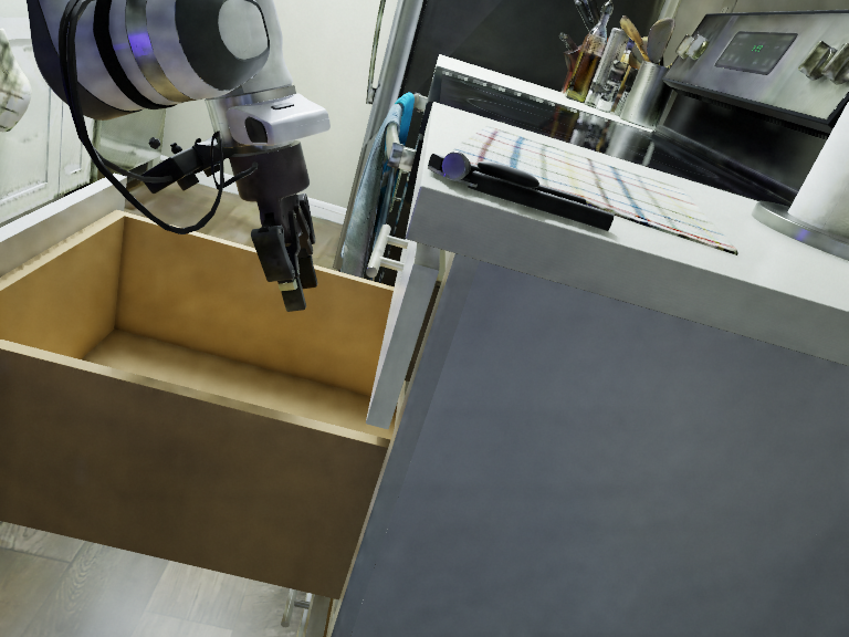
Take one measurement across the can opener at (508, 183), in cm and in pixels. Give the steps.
Actual size: about 13.8 cm
Edge pixels: (428, 159), (614, 215)
Size in the image = sqrt((614 - 428)^2 + (215 - 159)^2) = 194 px
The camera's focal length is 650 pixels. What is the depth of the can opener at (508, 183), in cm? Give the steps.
Depth = focal length * actual size / size in the image = 650 * 13.8 / 194 = 46.2 cm
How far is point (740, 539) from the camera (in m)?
0.580
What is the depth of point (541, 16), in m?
2.066
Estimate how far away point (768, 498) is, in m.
0.560
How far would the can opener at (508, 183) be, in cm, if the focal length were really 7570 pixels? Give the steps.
Depth = focal length * actual size / size in the image = 7570 * 13.8 / 194 = 538.5 cm
